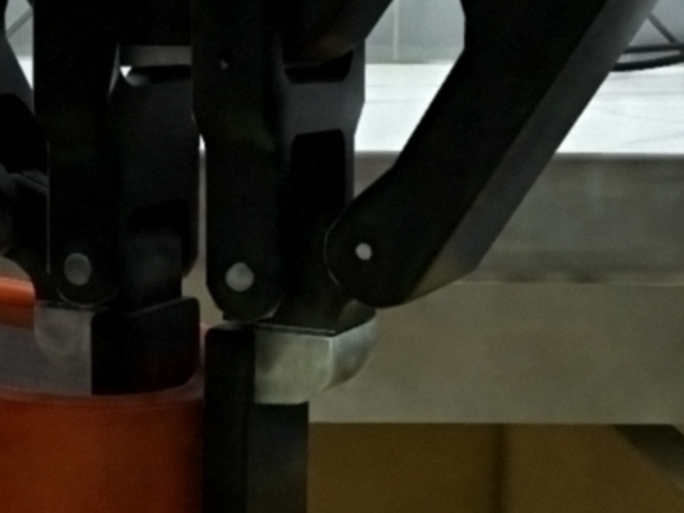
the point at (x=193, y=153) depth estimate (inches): 9.6
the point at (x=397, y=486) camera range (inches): 23.6
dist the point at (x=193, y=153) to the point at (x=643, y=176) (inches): 6.2
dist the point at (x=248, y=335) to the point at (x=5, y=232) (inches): 1.6
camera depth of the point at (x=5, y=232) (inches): 9.2
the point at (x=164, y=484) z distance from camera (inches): 8.9
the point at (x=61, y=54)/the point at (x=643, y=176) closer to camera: point at (x=61, y=54)
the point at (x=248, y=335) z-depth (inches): 8.7
